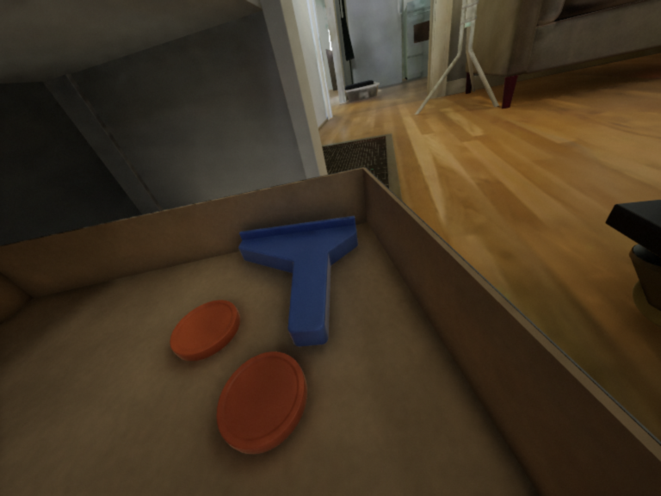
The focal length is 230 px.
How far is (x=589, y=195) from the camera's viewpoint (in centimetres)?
47.9

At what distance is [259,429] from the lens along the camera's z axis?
77 millimetres

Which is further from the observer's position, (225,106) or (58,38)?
(225,106)

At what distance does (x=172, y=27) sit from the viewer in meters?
0.219

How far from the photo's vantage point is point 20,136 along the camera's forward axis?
0.270m

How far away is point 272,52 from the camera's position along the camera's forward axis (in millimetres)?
252

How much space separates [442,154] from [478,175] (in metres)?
0.221

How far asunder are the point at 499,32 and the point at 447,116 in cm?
41.1

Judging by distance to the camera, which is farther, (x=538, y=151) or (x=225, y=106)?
(x=538, y=151)

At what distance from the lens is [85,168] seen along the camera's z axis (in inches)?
12.94

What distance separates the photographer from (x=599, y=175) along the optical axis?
0.532 meters

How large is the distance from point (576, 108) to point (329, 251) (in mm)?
1399

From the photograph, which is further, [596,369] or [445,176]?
[445,176]

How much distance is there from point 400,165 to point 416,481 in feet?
2.838

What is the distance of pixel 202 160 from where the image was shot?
1.101 ft

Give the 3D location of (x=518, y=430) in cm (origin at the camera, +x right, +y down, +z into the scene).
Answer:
(5.0, 4.8, 6.2)

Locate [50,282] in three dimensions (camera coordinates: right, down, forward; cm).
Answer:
(-20.4, 2.5, 17.0)

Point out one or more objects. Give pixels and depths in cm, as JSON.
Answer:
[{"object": "blue t-shaped block", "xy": [333, 238], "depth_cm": 15.2}, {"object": "red token", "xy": [276, 384], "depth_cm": 8.8}]
